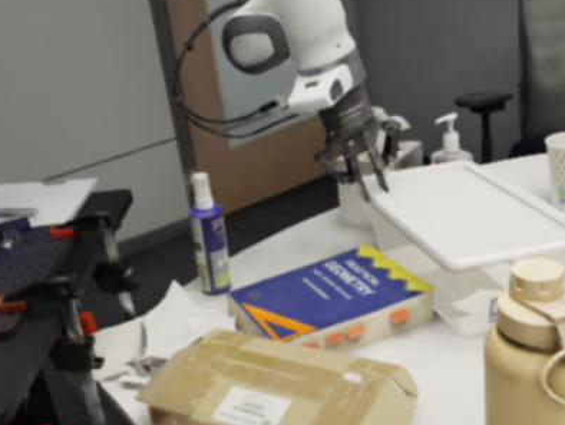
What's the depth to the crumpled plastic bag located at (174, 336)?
The crumpled plastic bag located at (174, 336) sits about 1035 mm away.
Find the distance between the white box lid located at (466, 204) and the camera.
That's 1065 mm.
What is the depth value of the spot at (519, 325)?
575 mm.
